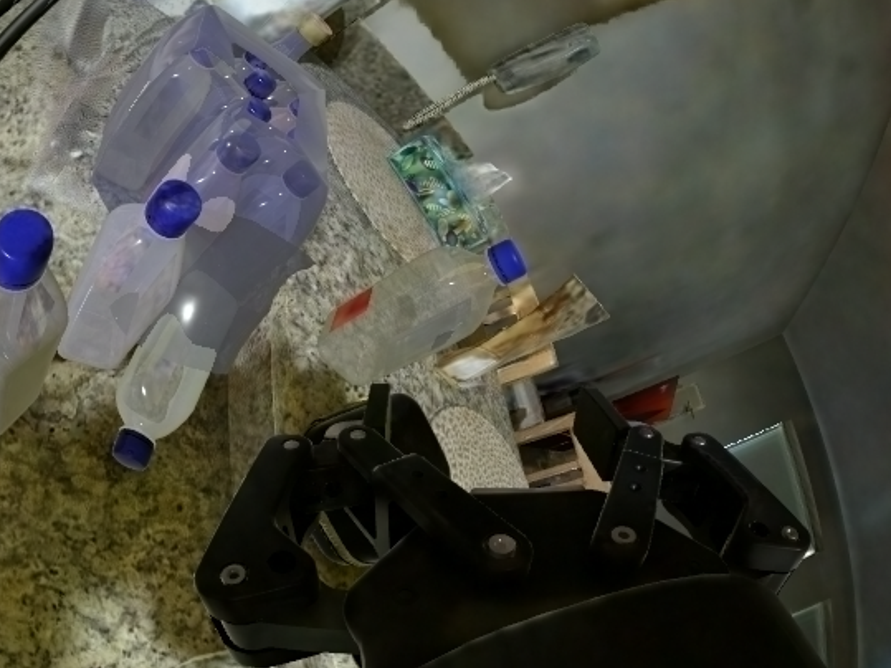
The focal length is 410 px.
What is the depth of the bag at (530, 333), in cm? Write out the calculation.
Real size ≈ 22.0 cm
Opposite edges: (456, 380), (593, 294)
Size in the image = √((593 − 456)² + (380 − 294)²) = 162 px
Distance from the camera = focal length × real size ÷ size in the image = 410 × 22.0 ÷ 162 = 55.7 cm
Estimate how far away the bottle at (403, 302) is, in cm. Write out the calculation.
Real size ≈ 7.4 cm
Opposite edges: (389, 274), (430, 355)
Size in the image = √((430 − 389)² + (355 − 274)²) = 91 px
Distance from the camera = focal length × real size ÷ size in the image = 410 × 7.4 ÷ 91 = 33.3 cm
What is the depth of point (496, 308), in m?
1.683
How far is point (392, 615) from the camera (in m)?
0.062
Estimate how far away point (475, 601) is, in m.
0.066
